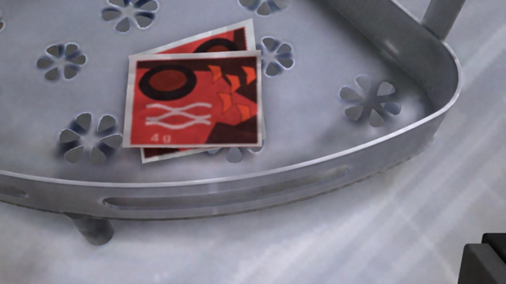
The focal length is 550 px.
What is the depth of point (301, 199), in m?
0.229
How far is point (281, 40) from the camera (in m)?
0.269
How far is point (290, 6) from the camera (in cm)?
28.0
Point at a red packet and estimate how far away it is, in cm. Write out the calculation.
Position in the image: (180, 119)
Edge pixels: (126, 100), (261, 98)
Apparent size = √((261 − 126)² + (100 − 98)²) = 135 px
Actual size ≈ 5.9 cm
Depth = focal length × actual size ÷ apparent size = 550 × 5.9 ÷ 135 = 24.0 cm
